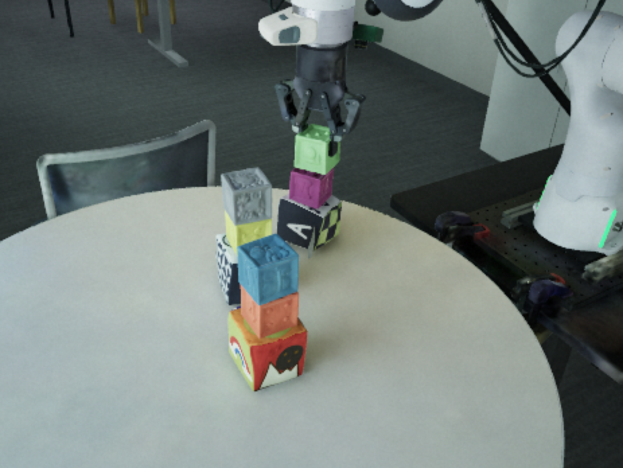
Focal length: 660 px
- the blue block at (x=261, y=279) camera distance (inches): 30.2
- the green block at (x=315, y=139) distance from lens (inches): 39.7
- sensor-to-grey block at (x=244, y=195) distance (inches): 35.4
- camera-to-orange block at (x=269, y=316) distance (inches): 31.7
- excess range of point (x=323, y=249) relative to the multicoloured number block at (x=271, y=359) (inches): 11.5
- foreground pick, point (x=440, y=203) vs point (x=397, y=367): point (x=397, y=367)
- point (x=237, y=319) z distance from camera (inches): 33.0
- distance camera to point (x=451, y=322) (inches): 38.2
